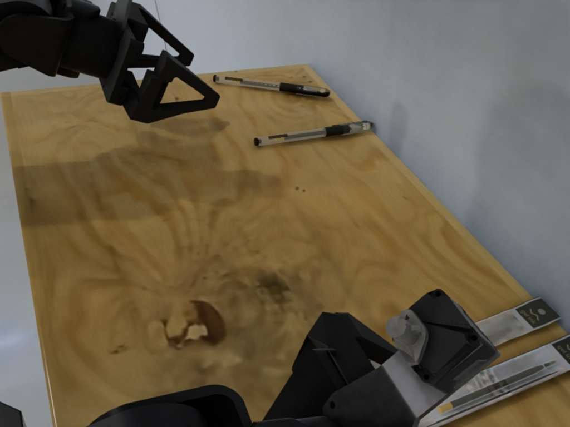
Prompt: i need the depth for the empty refill packet @ (531, 308)
Response: Approximately 492 mm

Prompt: depth from camera for the clear pen @ (257, 83)
Response: Approximately 738 mm

Prompt: Is the camera more than 900 mm away from the surface at (134, 378)?
Response: No

Prompt: Between the surface at (65, 48) and the surface at (335, 148), how much farther out is the latter?
Response: Approximately 139 mm

Prompt: What's the range from the camera to the surface at (95, 147)?
Response: Approximately 612 mm

Prompt: Give me the depth of the surface at (314, 385).
Response: Approximately 269 mm

Prompt: Please verify whether the lens is less than 1000 mm from the surface at (25, 79).
Response: No

Prompt: Estimate how far from the lens the surface at (57, 137) is.
Response: Approximately 617 mm

